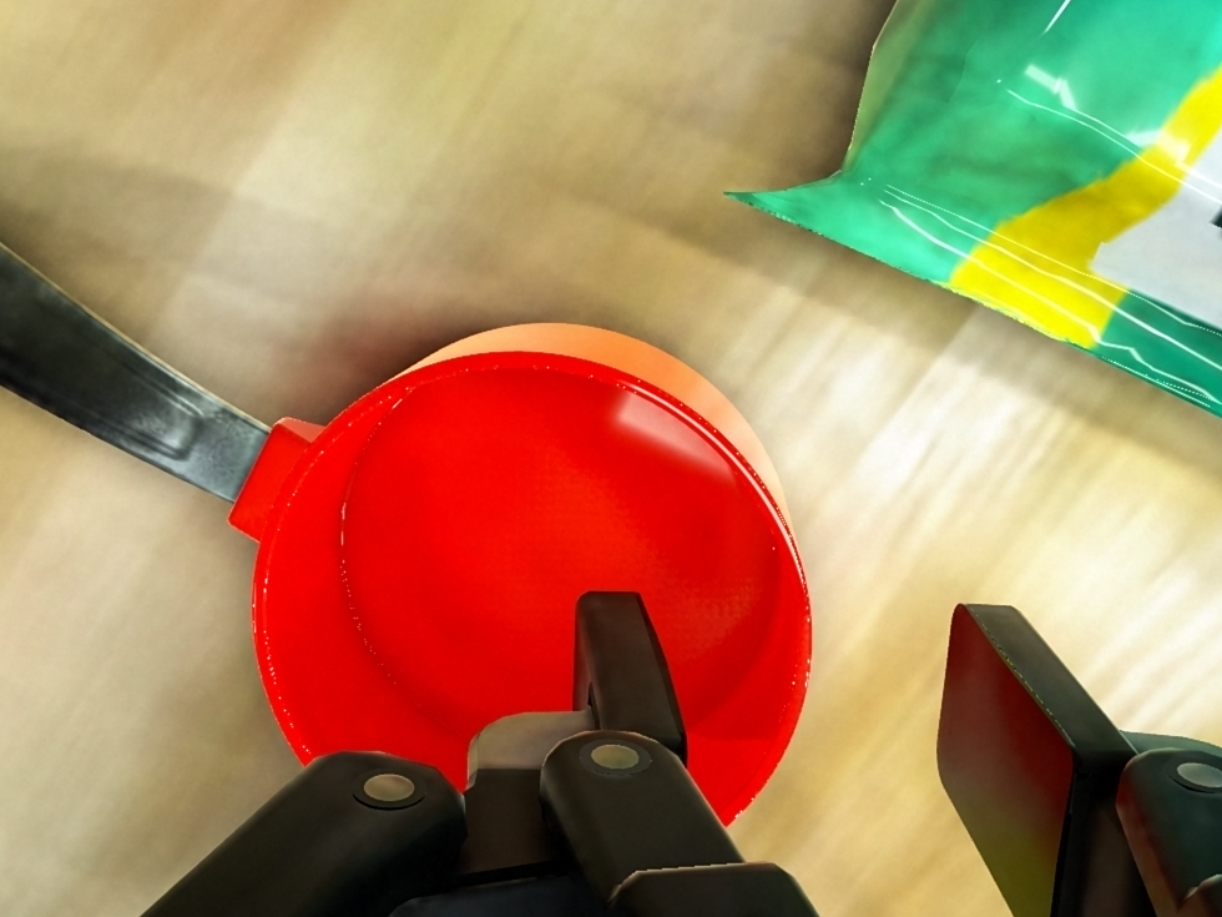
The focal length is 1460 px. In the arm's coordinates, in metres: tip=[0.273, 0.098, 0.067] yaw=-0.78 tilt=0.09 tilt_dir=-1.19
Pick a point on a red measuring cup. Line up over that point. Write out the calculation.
Red measuring cup: at (572, 458)
Where the gripper would land: (697, 511)
Error right in the image ≈ -0.018 m
Error up in the image ≈ 0.006 m
Image right, in the arm's axes = (cos(yaw), sin(yaw)) = (cos(-0.78), sin(-0.78)) = (0.711, -0.703)
Image up, in the arm's axes = (-sin(yaw), cos(yaw)) = (0.703, 0.711)
Move = error right · image right + error up · image up = -0.018 · (0.711, -0.703) + 0.006 · (0.703, 0.711) = (-0.009, 0.017) m
Goal = tip + move = (0.273, 0.098) + (-0.009, 0.017) = (0.264, 0.115) m
Length of the move = √((-0.009)² + 0.017²) = 0.019 m
Lined up to begin with (within 0.02 m)? 0.019 < 0.02, so yes
